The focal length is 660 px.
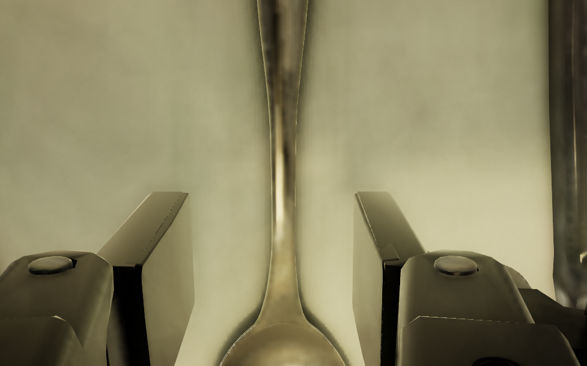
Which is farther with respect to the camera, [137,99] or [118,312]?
[137,99]

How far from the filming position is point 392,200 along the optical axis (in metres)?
0.107

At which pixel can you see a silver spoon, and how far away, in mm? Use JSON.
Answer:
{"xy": [276, 337], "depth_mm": 163}

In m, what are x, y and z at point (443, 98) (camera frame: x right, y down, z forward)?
(0.034, -0.019, 0.150)

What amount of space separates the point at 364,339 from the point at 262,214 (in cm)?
6.3

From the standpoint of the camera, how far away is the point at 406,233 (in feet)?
0.291

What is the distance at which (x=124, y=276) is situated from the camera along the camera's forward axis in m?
0.078

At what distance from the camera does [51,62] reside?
0.485 feet

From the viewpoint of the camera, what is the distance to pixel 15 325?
46mm

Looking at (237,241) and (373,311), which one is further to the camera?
(237,241)

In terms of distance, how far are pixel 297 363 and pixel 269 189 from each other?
4.6 centimetres

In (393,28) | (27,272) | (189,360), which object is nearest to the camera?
(27,272)

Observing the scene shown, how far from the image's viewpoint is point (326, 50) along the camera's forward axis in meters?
0.147

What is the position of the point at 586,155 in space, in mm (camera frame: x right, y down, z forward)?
(65, -6, 146)

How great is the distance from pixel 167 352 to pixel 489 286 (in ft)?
0.158

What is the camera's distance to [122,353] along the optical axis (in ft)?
0.255

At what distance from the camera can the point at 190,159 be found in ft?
0.504

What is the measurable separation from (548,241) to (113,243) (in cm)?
11.2
